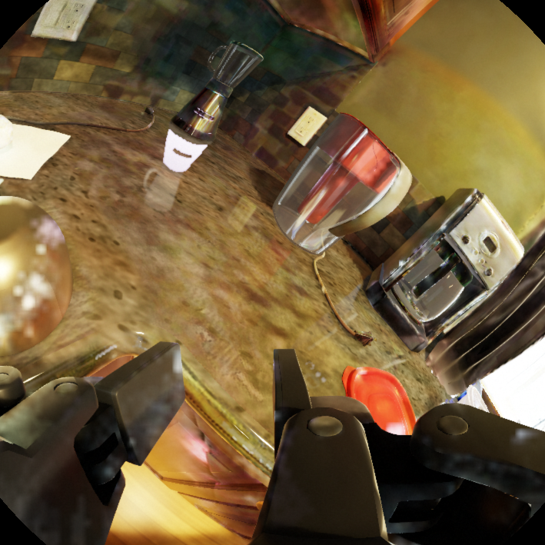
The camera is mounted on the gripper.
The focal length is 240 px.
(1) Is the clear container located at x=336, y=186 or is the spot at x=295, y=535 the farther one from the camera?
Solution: It's the clear container located at x=336, y=186.
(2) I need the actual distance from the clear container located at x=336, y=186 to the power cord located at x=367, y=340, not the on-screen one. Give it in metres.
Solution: roughly 0.247 m
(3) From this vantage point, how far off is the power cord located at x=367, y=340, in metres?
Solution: Depth: 0.346 m.
